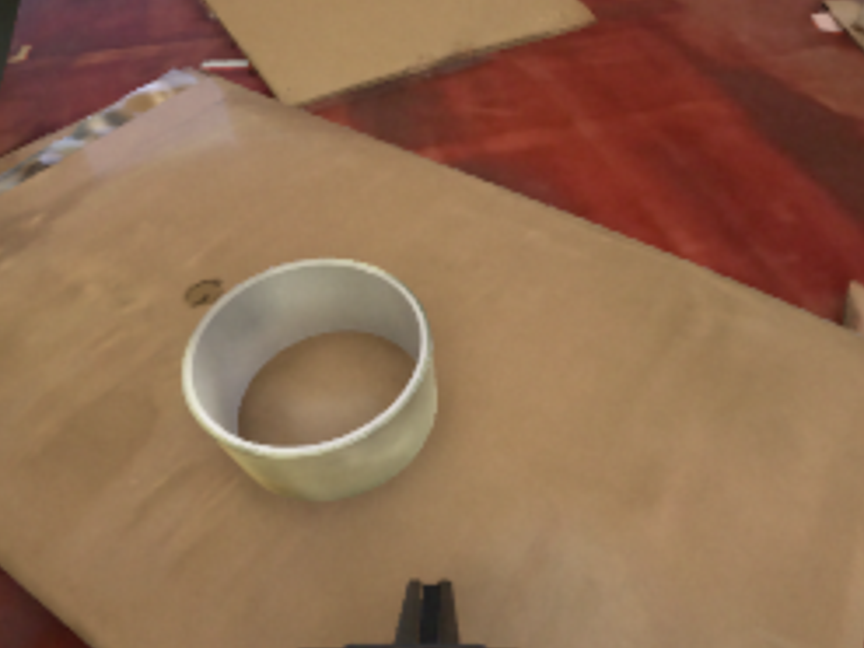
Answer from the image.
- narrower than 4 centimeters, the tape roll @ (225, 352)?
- no
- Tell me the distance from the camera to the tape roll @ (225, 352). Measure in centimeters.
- 23 centimeters
